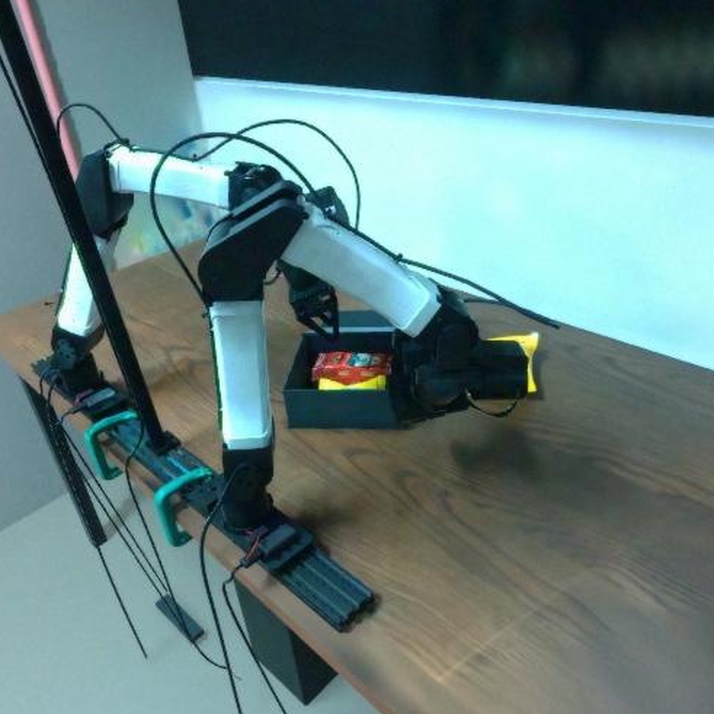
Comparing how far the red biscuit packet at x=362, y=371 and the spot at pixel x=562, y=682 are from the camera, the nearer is the spot at pixel x=562, y=682.
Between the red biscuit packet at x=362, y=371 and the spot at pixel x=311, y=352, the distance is 13 centimeters.
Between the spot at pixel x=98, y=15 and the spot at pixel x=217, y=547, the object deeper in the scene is the spot at pixel x=98, y=15.
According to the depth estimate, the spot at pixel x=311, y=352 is 120 centimeters from the camera.
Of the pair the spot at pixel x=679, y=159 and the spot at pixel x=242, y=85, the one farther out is the spot at pixel x=242, y=85.
